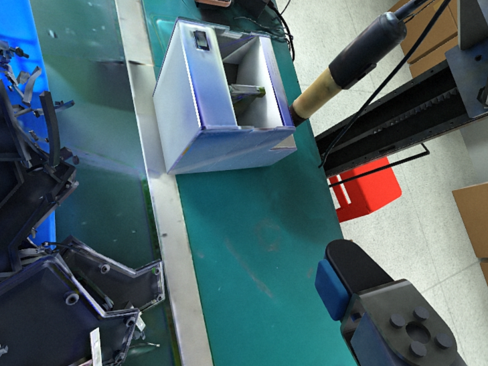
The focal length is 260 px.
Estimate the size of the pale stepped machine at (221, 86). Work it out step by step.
Actual size ≈ 18.7 cm
Opposite edges: (216, 24), (229, 169)
Apparent size = √((229 - 216)² + (169 - 24)²) = 146 px
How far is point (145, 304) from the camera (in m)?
0.312
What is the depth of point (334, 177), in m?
1.448
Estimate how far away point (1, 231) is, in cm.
20.3
